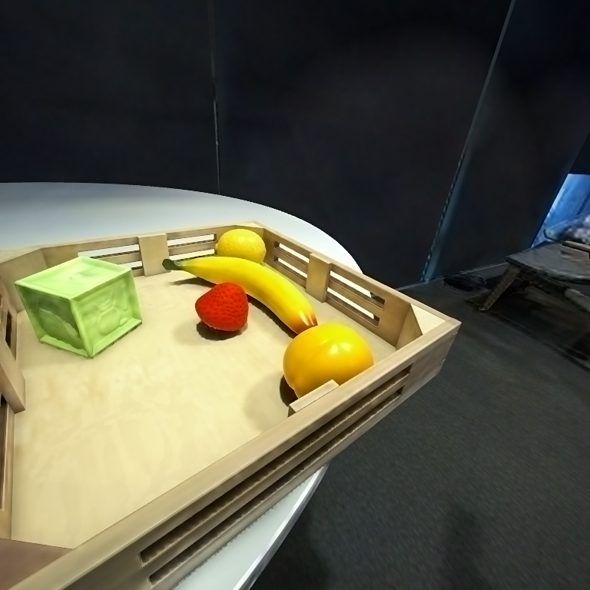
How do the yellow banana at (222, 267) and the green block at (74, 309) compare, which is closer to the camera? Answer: It's the green block.
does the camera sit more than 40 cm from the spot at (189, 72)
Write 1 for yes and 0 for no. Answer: 1
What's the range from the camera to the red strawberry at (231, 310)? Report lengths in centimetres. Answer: I'd estimate 24.2 cm.
